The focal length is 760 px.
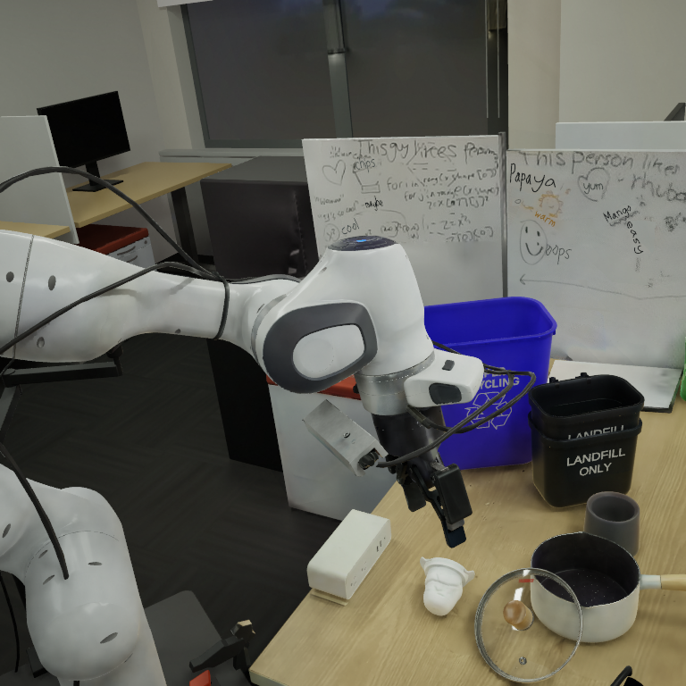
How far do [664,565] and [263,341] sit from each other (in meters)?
0.915

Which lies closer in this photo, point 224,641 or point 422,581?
point 224,641

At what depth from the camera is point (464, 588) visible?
127.6 centimetres

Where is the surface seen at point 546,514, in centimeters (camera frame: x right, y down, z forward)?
(38.3, 32.2, 142.8)

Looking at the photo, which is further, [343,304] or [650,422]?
[650,422]

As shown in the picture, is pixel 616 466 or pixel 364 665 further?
pixel 616 466

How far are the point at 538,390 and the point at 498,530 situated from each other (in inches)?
10.65

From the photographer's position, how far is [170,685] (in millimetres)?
1184

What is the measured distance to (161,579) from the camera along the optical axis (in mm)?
2468

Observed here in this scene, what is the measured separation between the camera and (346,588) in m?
1.256

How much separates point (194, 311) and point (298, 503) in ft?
6.564

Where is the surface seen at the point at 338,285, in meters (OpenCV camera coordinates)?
(-0.004, -0.055, 0.722)

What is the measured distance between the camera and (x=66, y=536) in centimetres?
80.4

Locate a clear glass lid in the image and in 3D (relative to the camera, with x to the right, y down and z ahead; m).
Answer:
(526,631), at (0.267, 0.421, 1.103)

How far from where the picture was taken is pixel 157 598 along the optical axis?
238.8 cm

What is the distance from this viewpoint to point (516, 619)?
3.575 feet

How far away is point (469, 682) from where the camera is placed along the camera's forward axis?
1.105 metres

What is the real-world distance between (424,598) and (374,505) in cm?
130.3

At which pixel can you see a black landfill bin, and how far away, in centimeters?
(588, 465), 138.4 centimeters

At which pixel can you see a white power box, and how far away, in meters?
(359,532), 1.344 meters
